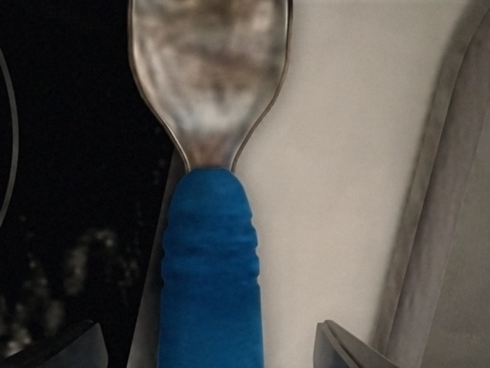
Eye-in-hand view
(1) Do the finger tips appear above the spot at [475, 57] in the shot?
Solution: No.
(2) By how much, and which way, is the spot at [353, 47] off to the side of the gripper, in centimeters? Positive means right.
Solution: 3.0
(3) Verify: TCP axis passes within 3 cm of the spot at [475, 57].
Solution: No.
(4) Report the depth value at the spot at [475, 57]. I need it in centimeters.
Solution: 12.9
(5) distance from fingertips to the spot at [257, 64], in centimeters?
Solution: 5.3
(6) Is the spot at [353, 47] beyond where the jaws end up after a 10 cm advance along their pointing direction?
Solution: No.
